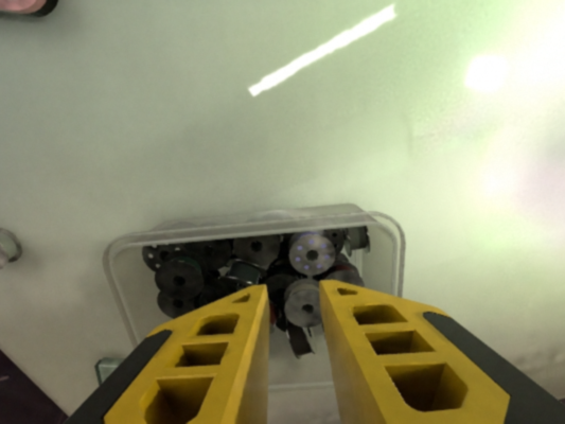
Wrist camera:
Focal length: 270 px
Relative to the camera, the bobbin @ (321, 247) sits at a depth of 123 mm.
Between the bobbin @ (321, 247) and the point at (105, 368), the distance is 155 mm.
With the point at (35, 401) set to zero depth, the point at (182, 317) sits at -707 mm.
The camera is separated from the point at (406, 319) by 63 mm.
